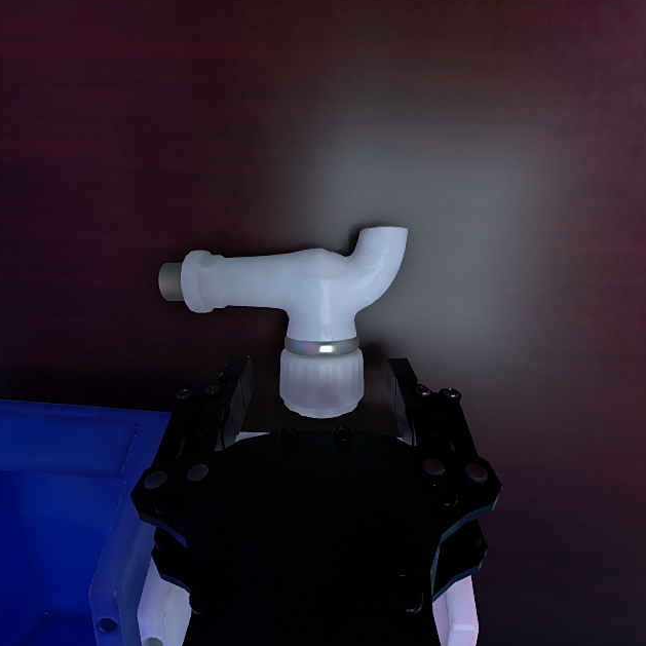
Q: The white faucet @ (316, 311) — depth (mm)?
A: Somewhere near 141 millimeters.
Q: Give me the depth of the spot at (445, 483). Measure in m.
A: It's roughly 0.084 meters from the lens.
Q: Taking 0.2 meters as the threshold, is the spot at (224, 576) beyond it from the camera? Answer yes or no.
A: No
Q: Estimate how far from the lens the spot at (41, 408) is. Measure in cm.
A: Close to 15.5 centimeters.
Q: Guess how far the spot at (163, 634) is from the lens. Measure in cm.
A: Depth: 12.4 centimeters.
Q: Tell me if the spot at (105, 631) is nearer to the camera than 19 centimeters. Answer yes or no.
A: Yes
